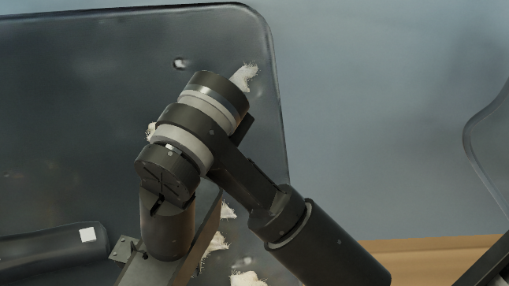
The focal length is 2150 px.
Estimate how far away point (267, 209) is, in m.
1.843
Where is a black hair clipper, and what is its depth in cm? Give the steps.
Position in the image: (27, 259)
Opposite edges: (14, 234), (24, 278)
Size in the image = sqrt((24 - 14)^2 + (278 - 234)^2) = 45 px
Physical size: about 4.5 cm
Depth = focal length * physical size / size in the image = 2150 * 4.5 / 45 = 215.0 cm
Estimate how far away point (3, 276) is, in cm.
210.8
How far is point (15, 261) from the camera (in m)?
2.108
